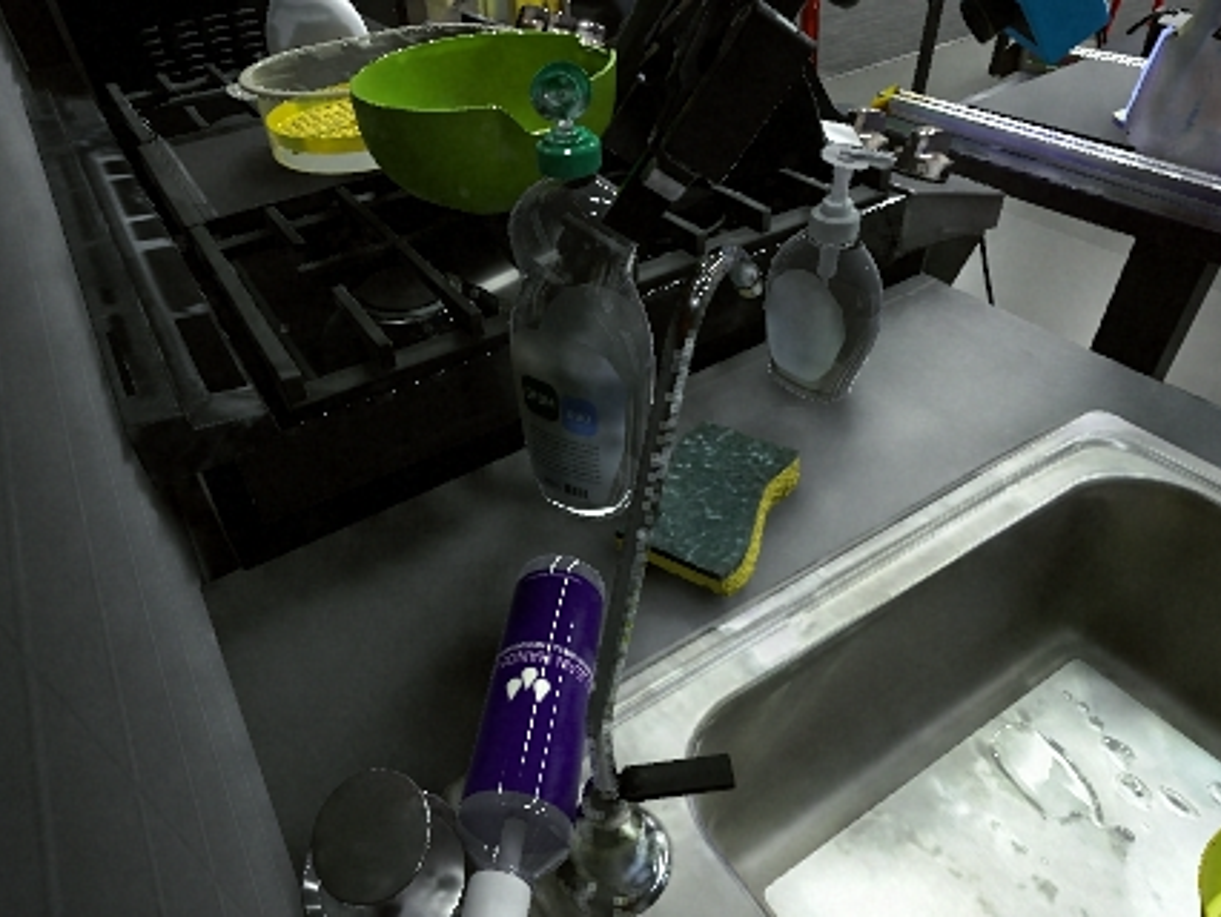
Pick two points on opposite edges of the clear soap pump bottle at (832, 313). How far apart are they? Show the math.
Actual size ≈ 7.9 cm
Edge pixels: (765, 313), (882, 313)
Apparent size = 882 - 765 = 117 px
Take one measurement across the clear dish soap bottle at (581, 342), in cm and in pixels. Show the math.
Actual size ≈ 24.9 cm
Edge pixels: (575, 63), (585, 520)
Apparent size = sqrt((585 - 575)^2 + (520 - 63)^2) = 457 px
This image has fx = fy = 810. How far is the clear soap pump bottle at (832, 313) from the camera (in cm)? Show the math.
Depth = focal length * actual size / apparent size = 810 * 7.9 / 117 = 54.7 cm
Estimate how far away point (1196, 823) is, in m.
0.456
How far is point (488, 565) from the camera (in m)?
0.473
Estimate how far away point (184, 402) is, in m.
0.437
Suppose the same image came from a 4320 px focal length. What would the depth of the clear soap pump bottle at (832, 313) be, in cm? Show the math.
Depth = focal length * actual size / apparent size = 4320 * 7.9 / 117 = 291.7 cm
